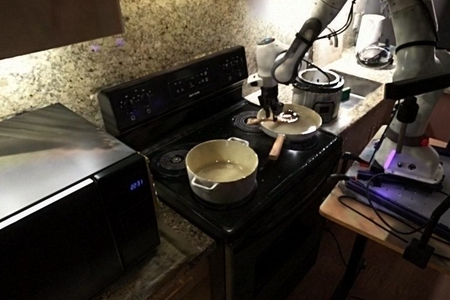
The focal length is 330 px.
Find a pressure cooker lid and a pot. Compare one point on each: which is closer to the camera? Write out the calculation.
Pressure cooker lid: pixel (376, 54), depth ≈ 242.8 cm
Pot: pixel (209, 165), depth ≈ 123.0 cm
Compare the depths: 123.0 < 242.8
Closer: pot
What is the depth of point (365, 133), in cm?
206.4
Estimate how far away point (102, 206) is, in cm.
78.6
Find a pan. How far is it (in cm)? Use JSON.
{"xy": [303, 125], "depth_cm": 150.5}
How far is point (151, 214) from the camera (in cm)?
93.0
